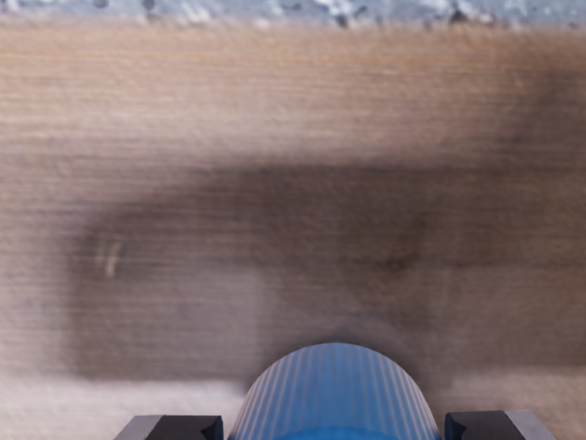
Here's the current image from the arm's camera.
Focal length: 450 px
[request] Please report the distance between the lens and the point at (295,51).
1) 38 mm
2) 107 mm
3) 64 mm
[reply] 2) 107 mm
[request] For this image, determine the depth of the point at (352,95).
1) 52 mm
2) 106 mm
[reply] 2) 106 mm
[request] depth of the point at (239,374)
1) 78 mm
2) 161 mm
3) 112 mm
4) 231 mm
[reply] 3) 112 mm
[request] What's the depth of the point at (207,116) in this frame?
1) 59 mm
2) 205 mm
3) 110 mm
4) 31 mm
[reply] 3) 110 mm
